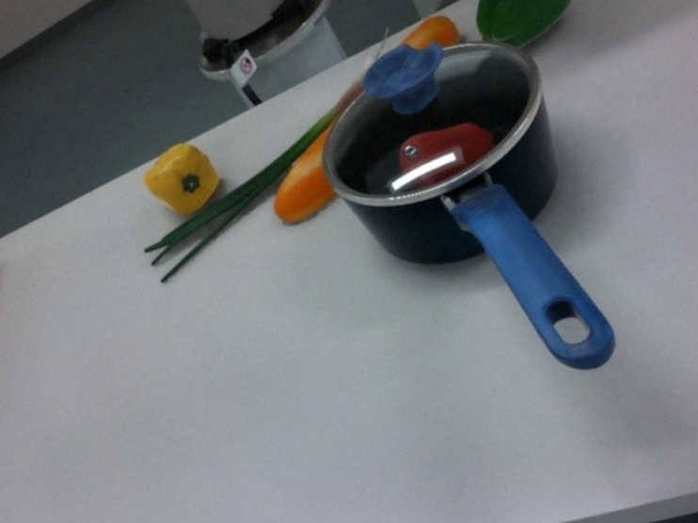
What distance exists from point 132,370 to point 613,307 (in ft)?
1.376

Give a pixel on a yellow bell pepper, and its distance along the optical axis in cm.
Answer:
(187, 185), 71.6 cm

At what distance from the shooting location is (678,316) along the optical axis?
411 millimetres

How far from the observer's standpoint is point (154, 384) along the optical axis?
1.932 feet

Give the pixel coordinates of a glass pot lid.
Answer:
(465, 88)

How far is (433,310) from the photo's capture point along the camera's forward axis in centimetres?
49.9

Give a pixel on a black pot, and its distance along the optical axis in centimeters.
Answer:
(502, 231), 38.2 centimeters

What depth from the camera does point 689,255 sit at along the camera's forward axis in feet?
1.423

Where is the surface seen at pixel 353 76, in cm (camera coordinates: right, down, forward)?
(0.5, -21.4, 77.6)

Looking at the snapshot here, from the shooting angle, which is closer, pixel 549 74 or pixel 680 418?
pixel 680 418

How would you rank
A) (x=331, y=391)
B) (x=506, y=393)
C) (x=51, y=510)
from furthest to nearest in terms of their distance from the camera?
(x=51, y=510)
(x=331, y=391)
(x=506, y=393)

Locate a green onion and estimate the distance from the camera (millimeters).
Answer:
[269, 172], 690 millimeters

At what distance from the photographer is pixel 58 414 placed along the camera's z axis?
62.5cm

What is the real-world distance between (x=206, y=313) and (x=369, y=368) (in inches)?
7.85

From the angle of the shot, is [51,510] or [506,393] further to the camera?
[51,510]

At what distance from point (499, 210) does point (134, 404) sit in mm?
371

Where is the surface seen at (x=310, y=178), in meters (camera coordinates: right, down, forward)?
(-0.037, -0.078, 0.634)

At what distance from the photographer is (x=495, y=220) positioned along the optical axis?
0.391 meters

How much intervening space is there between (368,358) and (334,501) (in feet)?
0.356

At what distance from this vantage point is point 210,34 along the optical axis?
103.3 cm

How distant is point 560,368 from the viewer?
42.3 centimetres
